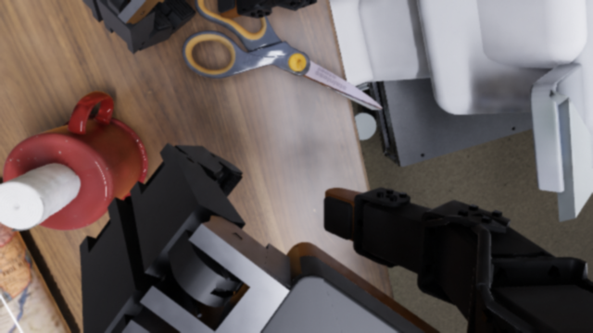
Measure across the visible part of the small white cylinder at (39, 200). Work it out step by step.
Actual size ~ 3.4 cm
Endpoints: (27, 172), (47, 217)
Size in the image = sqrt((47 - 27)**2 + (217 - 172)**2) = 49 px
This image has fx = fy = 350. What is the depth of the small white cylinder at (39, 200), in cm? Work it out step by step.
Depth = focal length * actual size / size in the image = 350 * 3.4 / 49 = 24.3 cm
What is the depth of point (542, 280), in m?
0.125
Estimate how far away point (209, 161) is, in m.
0.172
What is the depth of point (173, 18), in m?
0.300
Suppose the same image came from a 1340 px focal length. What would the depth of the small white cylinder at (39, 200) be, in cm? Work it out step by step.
Depth = focal length * actual size / size in the image = 1340 * 3.4 / 49 = 93.0 cm
